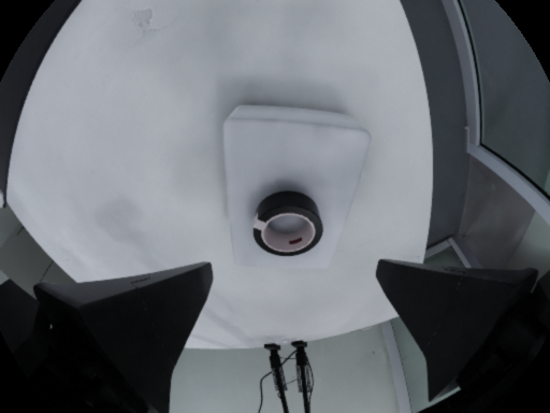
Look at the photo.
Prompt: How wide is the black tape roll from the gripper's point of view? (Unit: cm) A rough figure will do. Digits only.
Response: 5

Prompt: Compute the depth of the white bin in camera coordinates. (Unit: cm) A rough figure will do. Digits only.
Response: 14

